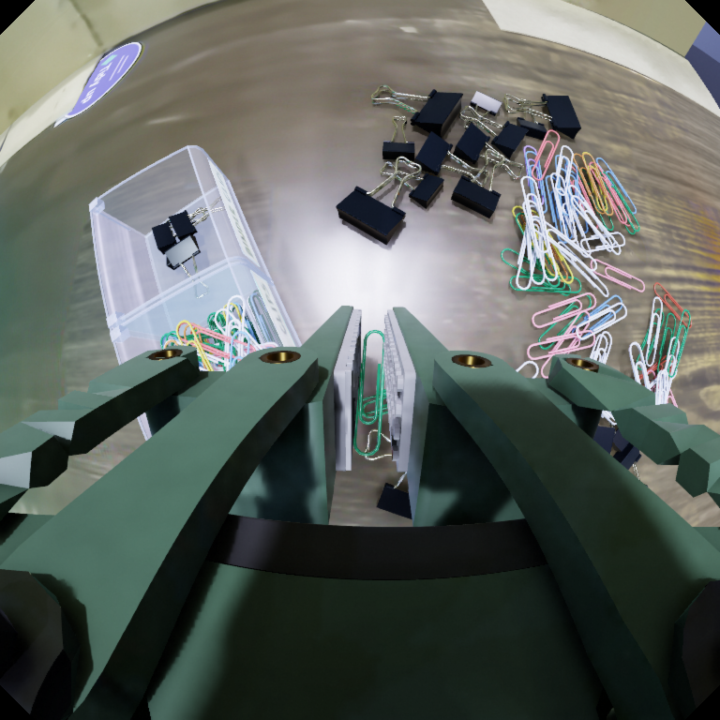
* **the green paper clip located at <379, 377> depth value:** 12 centimetres
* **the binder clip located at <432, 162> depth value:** 17 centimetres
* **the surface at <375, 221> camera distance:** 16 centimetres
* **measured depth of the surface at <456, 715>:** 1 centimetre
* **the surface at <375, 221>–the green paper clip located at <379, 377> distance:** 9 centimetres
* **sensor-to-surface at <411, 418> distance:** 6 centimetres
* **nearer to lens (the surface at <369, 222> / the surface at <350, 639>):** The surface at <350, 639>
